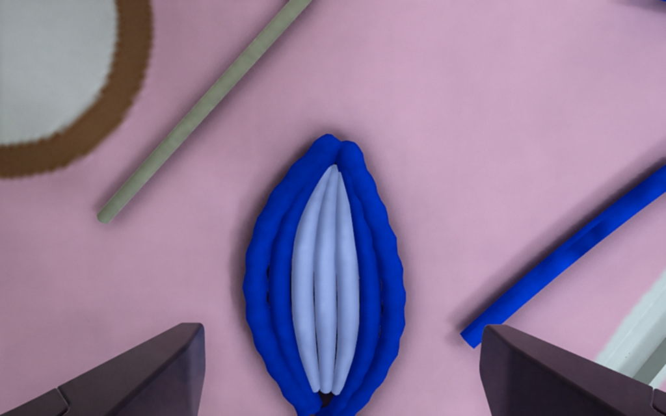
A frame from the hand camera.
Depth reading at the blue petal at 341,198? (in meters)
0.137
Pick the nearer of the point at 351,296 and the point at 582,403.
point at 582,403
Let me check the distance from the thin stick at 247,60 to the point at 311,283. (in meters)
0.054
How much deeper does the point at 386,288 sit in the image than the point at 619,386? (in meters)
0.064
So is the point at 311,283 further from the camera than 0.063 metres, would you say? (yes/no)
Yes
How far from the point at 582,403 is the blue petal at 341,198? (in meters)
0.073
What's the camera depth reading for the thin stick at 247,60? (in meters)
0.131
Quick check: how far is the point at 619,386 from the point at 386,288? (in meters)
0.069
